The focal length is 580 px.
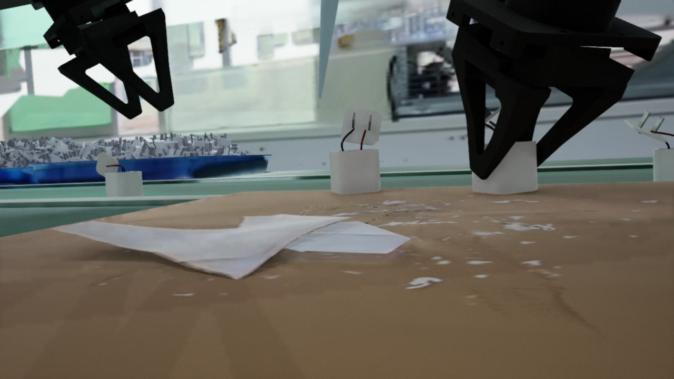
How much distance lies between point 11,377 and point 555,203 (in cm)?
25.3

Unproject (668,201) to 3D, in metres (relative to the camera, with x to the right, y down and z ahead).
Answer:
(0.156, 0.006, 0.274)

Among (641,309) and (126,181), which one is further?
(126,181)

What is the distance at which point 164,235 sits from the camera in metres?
0.220

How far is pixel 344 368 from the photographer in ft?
0.310

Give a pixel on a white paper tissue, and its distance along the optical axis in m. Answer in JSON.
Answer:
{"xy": [231, 246], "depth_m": 0.194}

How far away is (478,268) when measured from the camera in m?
0.159

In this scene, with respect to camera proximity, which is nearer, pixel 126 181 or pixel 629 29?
pixel 629 29

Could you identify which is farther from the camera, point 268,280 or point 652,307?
point 268,280

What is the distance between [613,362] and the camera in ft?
0.297

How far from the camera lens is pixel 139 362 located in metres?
0.102

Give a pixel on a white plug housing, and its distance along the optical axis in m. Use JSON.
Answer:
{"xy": [346, 176], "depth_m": 0.410}

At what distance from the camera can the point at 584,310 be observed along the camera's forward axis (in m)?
0.117

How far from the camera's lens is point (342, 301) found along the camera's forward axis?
13.4cm

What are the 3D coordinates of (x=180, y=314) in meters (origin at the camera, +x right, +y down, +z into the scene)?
(-0.035, 0.028, 0.131)

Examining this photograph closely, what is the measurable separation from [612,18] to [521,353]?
26.1 cm

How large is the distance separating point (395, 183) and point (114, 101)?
1.064 ft

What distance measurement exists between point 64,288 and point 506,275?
122mm

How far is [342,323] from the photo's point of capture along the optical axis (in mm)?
118
